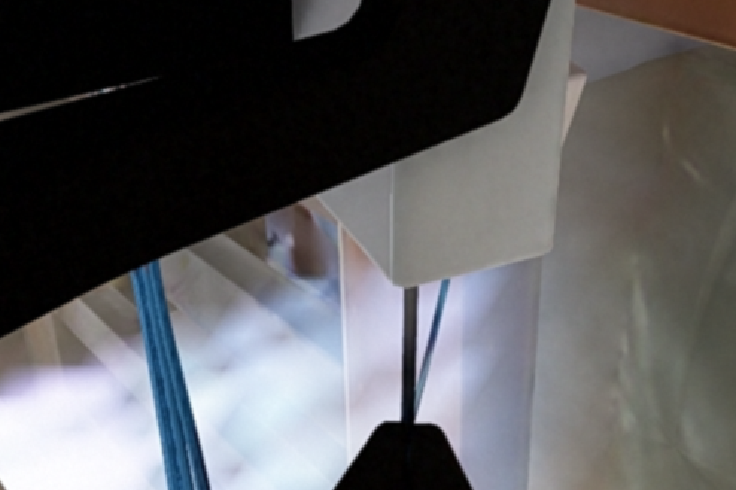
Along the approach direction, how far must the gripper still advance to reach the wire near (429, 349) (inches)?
The wire near (429, 349) is 3.7 in ahead.
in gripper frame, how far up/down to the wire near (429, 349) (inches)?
It's 2.0 in down in the gripper's frame.
